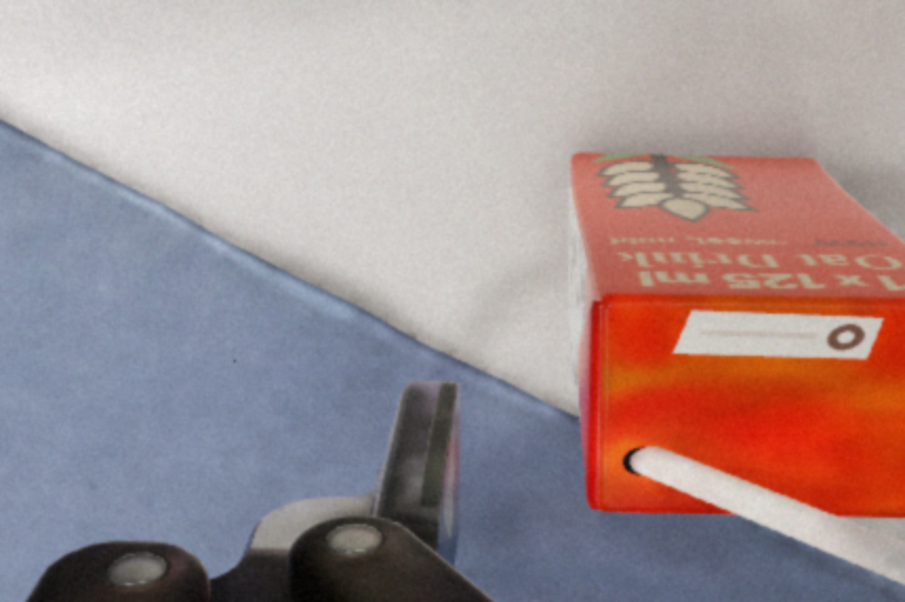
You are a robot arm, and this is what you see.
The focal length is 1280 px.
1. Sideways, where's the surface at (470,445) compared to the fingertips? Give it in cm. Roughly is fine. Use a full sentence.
I need to move sideways to line up with the surface at (470,445), and the move is 4 cm to the left.
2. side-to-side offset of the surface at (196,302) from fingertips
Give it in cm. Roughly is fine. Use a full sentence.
The lateral offset of the surface at (196,302) from the gripper fingertips is 10 cm to the left.
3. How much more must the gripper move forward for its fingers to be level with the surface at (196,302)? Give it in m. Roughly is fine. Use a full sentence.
Measured along the approach axis, the fingertips are short of the surface at (196,302) by 0.08 m.
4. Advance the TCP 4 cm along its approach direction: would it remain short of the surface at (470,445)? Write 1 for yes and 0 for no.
1
